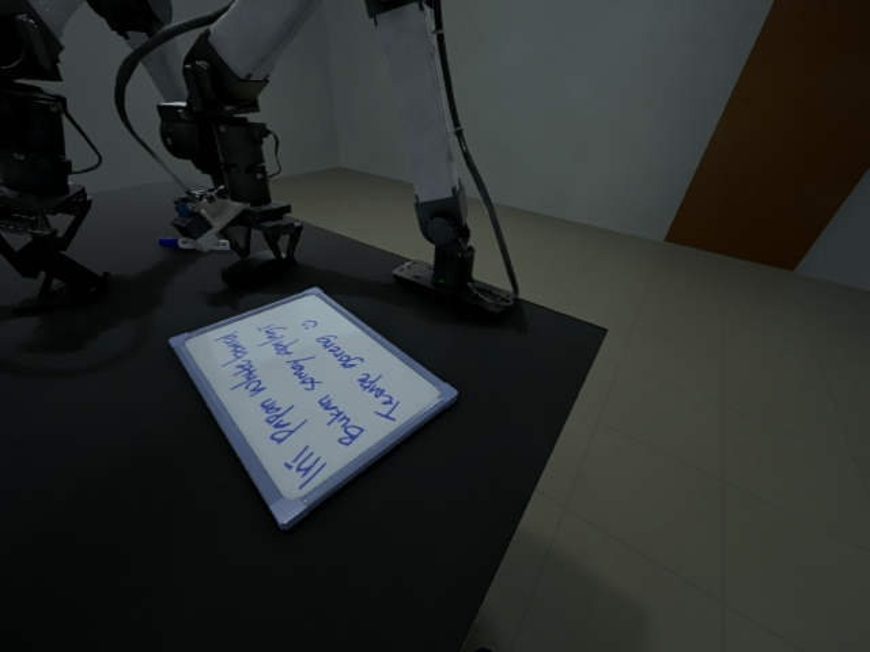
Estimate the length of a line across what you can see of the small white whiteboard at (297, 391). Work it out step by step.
True size ≈ 19.5 cm
Endpoints: (226, 435), (386, 339)
Apparent size = √((386 - 226)² + (435 - 339)²) = 187 px
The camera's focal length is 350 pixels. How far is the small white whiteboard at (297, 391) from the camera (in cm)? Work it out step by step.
Depth = focal length × true size / apparent size = 350 × 19.5 / 187 = 36.5 cm
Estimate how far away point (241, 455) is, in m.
0.30
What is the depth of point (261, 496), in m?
0.28
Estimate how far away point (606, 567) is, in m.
0.92
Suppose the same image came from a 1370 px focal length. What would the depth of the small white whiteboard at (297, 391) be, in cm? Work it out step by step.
Depth = focal length × true size / apparent size = 1370 × 19.5 / 187 = 142.9 cm
